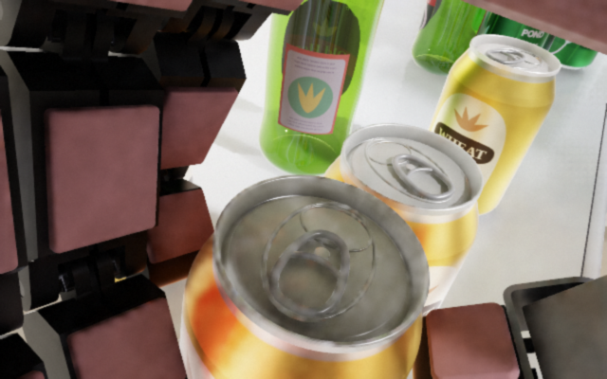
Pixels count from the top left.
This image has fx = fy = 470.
Depth of the point at (581,334) from the viewer? Answer in a sentence.
The depth is 11.2 cm.
I'd like to know which is nearer the camera: the point at (409,333) or the point at (48,11). Answer in a sentence.
The point at (48,11) is closer to the camera.
Is the point at (33,56) less than 5 cm from the camera? Yes or no?
no
How far is the point at (33,56) located from the point at (118,316)? Tell me briefly.
About 5.7 cm apart.
From where the camera is, is the point at (118,316) the more distant one compared to the point at (15,190)? Yes or no?
yes
Please tell me the depth of the point at (91,32) as seen from the camera. Tell me briefly.
9.4 cm, roughly.
dist the point at (15,190) to the point at (409,333)? Tell me briefly.
Roughly 8.8 cm in a straight line.
